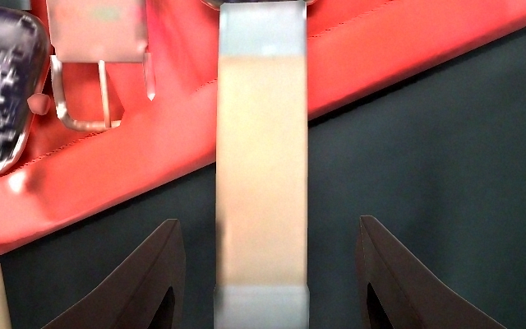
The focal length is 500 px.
- What distance along the pointing axis separates the jaws from the surface at 259,148, in cm? No need to be exact.
- Around 1 cm forward.
- How far do I shift left or right to line up with the surface at 83,159, in cm? No need to be exact.
- 4 cm to the left.
- Estimate the camera's range to the surface at 83,159. In cm, please. No need to be exact.
- 12 cm, roughly.
